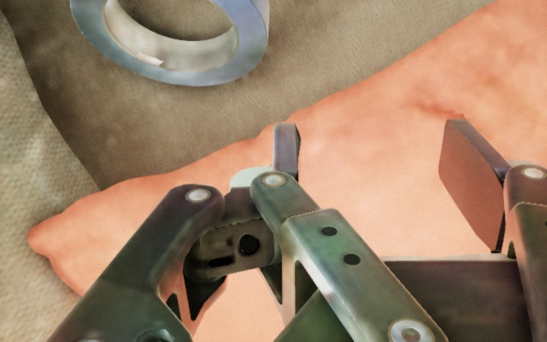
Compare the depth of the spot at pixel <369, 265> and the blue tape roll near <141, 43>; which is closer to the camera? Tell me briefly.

Going with the spot at pixel <369, 265>.

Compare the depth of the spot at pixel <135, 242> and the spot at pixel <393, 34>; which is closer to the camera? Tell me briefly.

Going with the spot at pixel <135, 242>.

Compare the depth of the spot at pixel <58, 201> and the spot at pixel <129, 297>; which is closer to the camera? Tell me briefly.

Going with the spot at pixel <129, 297>.

